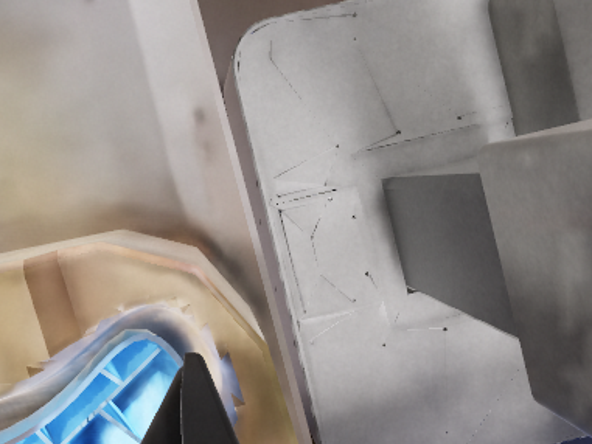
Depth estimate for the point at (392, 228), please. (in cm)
61.9 cm
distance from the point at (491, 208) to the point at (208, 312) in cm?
28.8 cm
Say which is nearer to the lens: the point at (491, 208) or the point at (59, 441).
the point at (59, 441)
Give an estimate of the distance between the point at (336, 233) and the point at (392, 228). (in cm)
6.0 cm
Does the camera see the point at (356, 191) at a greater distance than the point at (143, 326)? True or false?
true
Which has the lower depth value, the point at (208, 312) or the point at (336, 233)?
the point at (208, 312)
